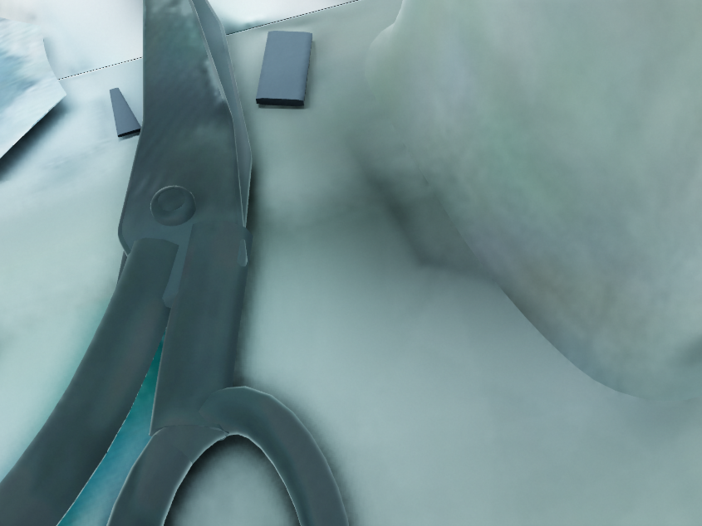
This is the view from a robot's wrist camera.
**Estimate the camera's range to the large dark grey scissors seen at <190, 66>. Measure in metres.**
about 0.178 m

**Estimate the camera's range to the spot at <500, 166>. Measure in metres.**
about 0.151 m

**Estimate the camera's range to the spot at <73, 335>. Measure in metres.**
about 0.146 m

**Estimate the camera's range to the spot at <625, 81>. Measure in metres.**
about 0.097 m

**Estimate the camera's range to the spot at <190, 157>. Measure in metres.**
about 0.160 m

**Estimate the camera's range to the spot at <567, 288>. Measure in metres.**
about 0.143 m

